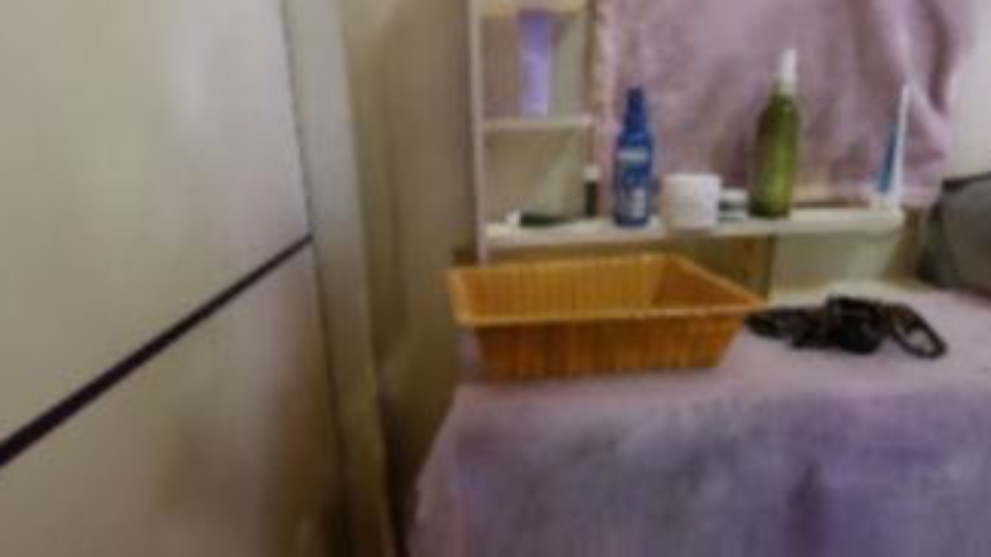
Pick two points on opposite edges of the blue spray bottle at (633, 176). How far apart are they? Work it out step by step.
Actual size ≈ 12.5 cm
Edge pixels: (631, 226), (636, 110)
Size in the image = √((636 − 631)² + (226 − 110)²) = 116 px
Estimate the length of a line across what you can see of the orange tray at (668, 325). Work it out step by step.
Actual size ≈ 25.1 cm
Edge pixels: (471, 324), (770, 305)
Size in the image = √((770 − 471)² + (324 − 305)²) = 300 px
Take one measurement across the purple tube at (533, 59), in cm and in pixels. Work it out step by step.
Actual size ≈ 9.4 cm
Edge pixels: (533, 9), (533, 100)
Size in the image = 100 − 9 = 91 px
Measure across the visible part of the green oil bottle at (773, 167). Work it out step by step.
Actual size ≈ 15.5 cm
Edge pixels: (768, 219), (784, 73)
Size in the image = √((784 − 768)² + (219 − 73)²) = 147 px
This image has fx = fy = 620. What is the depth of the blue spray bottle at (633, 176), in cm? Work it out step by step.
Depth = focal length × actual size / size in the image = 620 × 12.5 / 116 = 66.8 cm
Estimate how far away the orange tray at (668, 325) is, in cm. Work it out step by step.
Depth = focal length × actual size / size in the image = 620 × 25.1 / 300 = 51.9 cm
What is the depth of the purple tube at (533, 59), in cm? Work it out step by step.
Depth = focal length × actual size / size in the image = 620 × 9.4 / 91 = 64.0 cm
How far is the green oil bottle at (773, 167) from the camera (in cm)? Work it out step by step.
Depth = focal length × actual size / size in the image = 620 × 15.5 / 147 = 65.4 cm
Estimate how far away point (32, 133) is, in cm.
29.6
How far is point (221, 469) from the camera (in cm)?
49.0
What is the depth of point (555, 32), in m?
0.72
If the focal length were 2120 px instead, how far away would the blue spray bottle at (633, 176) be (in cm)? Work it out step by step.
Depth = focal length × actual size / size in the image = 2120 × 12.5 / 116 = 228.4 cm
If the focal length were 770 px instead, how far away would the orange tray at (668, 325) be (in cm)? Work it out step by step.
Depth = focal length × actual size / size in the image = 770 × 25.1 / 300 = 64.4 cm
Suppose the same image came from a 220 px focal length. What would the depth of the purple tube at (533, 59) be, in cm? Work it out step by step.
Depth = focal length × actual size / size in the image = 220 × 9.4 / 91 = 22.7 cm
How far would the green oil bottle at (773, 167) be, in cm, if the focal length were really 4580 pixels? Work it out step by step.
Depth = focal length × actual size / size in the image = 4580 × 15.5 / 147 = 482.9 cm
